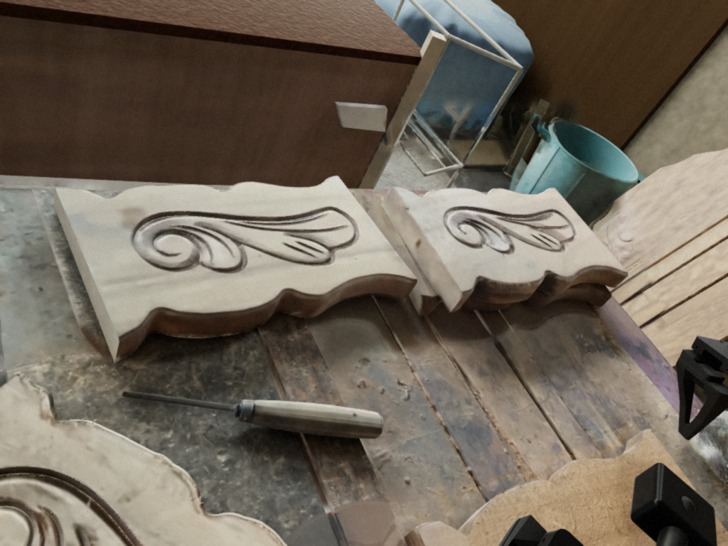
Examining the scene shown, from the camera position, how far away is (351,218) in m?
0.687

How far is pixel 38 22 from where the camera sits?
3.403 ft

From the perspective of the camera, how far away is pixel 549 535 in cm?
31.7

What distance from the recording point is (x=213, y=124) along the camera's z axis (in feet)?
4.620

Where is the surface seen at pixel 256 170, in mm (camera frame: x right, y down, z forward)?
(-303, -287, 1603)

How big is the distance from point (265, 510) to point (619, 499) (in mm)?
342

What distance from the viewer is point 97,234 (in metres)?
0.521

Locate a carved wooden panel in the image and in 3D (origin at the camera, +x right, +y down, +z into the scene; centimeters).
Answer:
[504, 259], at (17.2, -1.7, 69.8)

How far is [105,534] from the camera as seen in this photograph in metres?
0.359

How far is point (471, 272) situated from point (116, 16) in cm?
89.3

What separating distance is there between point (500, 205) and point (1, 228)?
0.586 meters

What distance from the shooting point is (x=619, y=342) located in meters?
0.798

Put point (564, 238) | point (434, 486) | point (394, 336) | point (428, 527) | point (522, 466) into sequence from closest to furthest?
point (428, 527) → point (434, 486) → point (522, 466) → point (394, 336) → point (564, 238)

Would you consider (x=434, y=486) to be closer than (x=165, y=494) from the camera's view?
No

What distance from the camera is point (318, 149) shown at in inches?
65.58

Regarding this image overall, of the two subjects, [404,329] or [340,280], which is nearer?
[340,280]

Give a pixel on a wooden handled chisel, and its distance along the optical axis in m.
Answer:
(293,415), 0.477 m

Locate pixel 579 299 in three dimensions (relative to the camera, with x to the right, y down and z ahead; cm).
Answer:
(31.2, 3.9, 82.2)

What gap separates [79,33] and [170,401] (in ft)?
3.043
